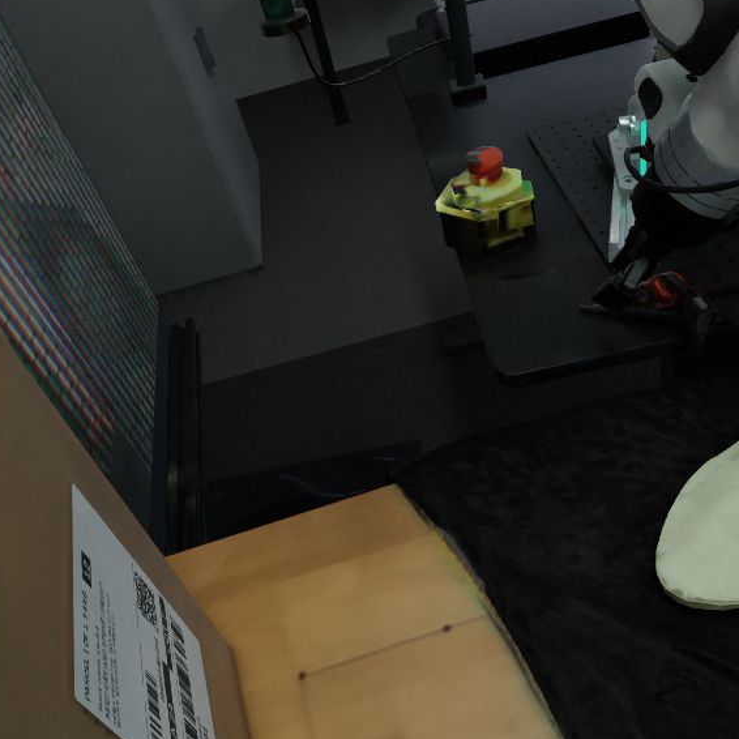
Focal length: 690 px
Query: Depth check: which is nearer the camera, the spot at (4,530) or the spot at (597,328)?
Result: The spot at (4,530), by the look of it.
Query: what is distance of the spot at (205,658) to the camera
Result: Close to 42 centimetres.
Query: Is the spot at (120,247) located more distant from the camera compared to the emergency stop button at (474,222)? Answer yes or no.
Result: yes
